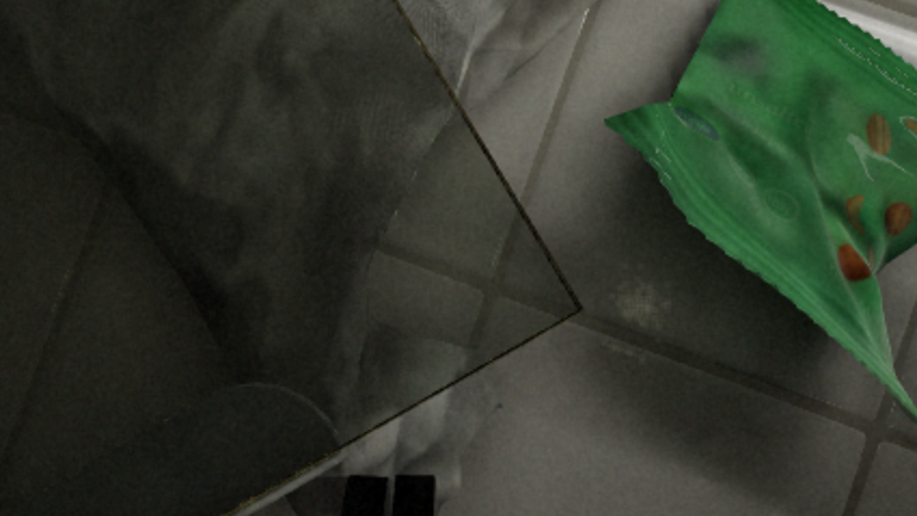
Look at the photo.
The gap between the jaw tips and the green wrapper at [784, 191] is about 10.5 centimetres.
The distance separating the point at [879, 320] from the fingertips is 11.2 centimetres.
